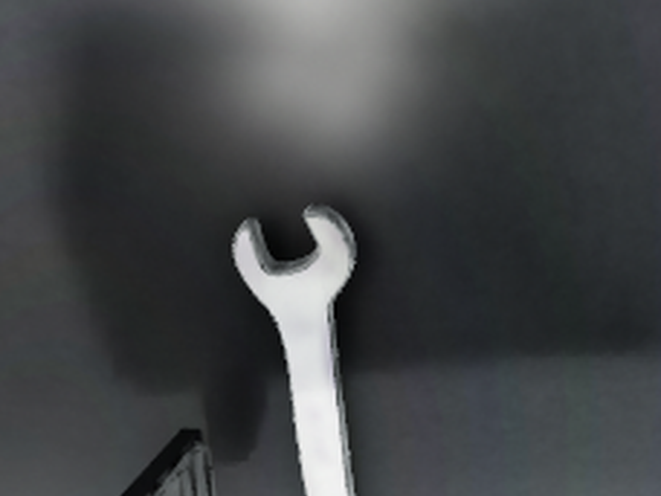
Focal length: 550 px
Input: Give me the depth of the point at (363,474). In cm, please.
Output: Approximately 14.0 cm.
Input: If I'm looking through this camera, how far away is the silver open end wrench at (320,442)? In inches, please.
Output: Somewhere near 5.1 in.
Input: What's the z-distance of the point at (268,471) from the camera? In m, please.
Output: Looks like 0.143 m.
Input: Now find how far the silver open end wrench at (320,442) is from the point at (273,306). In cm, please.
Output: Looks like 3.6 cm.
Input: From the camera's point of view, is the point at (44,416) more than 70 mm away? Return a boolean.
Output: True
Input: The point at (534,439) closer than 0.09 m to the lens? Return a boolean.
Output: False
